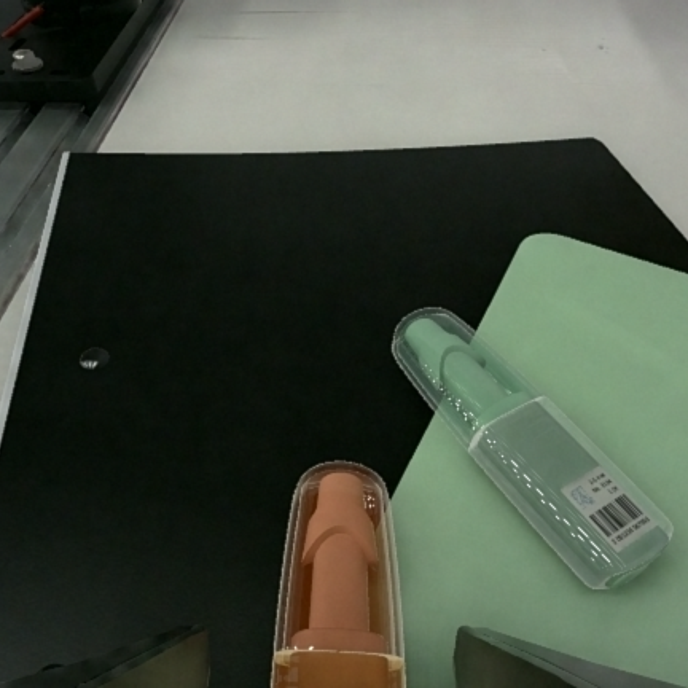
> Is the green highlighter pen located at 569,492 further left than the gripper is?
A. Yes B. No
B. No
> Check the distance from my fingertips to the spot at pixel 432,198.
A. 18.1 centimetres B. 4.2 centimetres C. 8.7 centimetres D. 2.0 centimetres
A. 18.1 centimetres
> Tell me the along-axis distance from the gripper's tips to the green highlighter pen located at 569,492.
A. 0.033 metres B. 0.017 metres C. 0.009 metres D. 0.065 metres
A. 0.033 metres
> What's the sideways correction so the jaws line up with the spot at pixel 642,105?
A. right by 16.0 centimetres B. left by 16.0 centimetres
A. right by 16.0 centimetres
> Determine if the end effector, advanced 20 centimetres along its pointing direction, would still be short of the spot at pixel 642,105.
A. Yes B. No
A. Yes
